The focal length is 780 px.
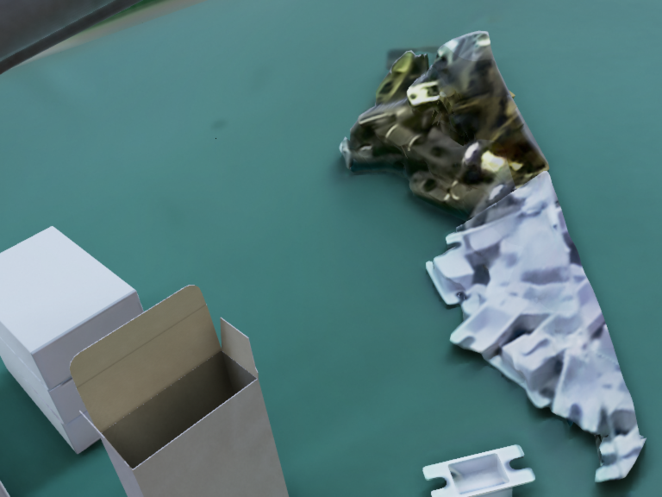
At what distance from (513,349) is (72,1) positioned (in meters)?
0.44

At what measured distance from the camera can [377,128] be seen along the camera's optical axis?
70.7 cm

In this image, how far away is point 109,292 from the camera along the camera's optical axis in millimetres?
472

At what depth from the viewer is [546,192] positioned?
2.075ft

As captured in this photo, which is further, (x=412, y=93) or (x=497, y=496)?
(x=412, y=93)

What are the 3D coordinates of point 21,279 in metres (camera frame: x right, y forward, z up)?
(-0.198, 0.495, -0.020)

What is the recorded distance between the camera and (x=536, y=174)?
0.67 metres

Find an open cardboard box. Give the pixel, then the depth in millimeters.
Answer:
(134, 388), 359 millimeters

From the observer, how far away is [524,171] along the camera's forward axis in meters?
0.66

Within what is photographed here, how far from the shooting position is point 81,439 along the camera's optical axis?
1.600ft

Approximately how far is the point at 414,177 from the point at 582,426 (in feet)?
0.94

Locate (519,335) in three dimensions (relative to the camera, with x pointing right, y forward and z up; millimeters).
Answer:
(125, 515, -57)

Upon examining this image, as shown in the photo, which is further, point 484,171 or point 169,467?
point 484,171

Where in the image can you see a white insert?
(490, 472)

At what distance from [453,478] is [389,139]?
340mm

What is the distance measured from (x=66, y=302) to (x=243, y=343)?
0.517 feet

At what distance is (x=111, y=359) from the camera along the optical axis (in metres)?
0.34

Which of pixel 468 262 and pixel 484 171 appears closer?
pixel 468 262

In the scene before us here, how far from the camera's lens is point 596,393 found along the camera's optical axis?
18.37 inches
